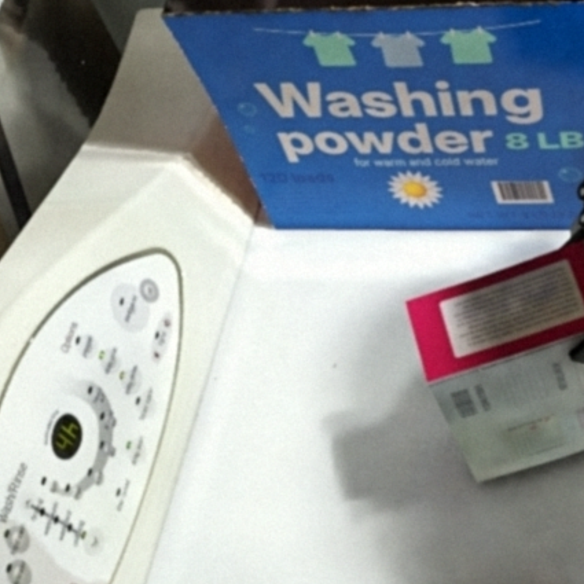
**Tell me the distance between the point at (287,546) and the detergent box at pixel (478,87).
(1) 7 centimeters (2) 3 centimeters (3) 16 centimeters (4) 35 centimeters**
(4)

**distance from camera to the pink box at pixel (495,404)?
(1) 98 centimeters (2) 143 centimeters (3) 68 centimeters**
(1)

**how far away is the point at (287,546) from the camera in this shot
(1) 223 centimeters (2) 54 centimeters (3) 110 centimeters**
(3)

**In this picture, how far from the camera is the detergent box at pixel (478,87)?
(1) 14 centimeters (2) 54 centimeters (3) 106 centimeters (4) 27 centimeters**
(3)

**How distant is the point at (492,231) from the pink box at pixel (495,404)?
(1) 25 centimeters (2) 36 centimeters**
(1)

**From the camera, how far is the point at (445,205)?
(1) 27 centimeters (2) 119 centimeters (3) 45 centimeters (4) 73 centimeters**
(2)

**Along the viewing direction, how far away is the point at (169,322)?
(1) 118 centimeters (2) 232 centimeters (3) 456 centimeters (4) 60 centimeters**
(1)

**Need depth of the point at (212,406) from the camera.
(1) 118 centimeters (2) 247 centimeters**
(1)

